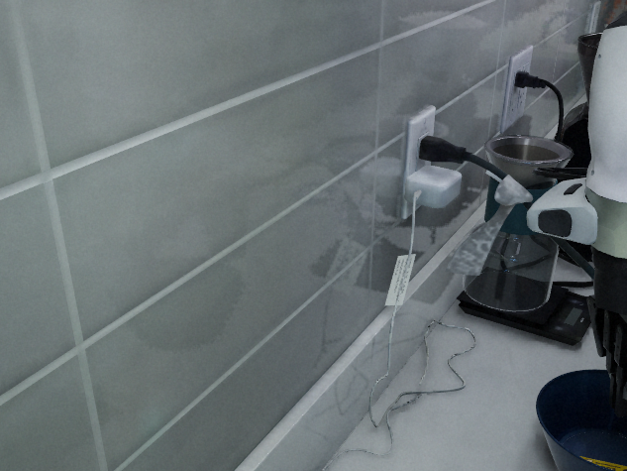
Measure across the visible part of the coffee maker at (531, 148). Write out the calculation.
Real span ≈ 10.8 cm
Edges: (486, 143), (570, 154)
Span in pixels = √((570 − 486)² + (154 − 143)²) = 85 px
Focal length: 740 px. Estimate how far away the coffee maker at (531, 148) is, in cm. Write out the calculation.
Depth = focal length × real span / span in pixels = 740 × 10.8 / 85 = 94.0 cm
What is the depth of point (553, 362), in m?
0.971
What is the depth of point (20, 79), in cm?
33.9
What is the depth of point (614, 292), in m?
0.597
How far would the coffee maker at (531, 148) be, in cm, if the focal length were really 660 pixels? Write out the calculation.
Depth = focal length × real span / span in pixels = 660 × 10.8 / 85 = 83.9 cm
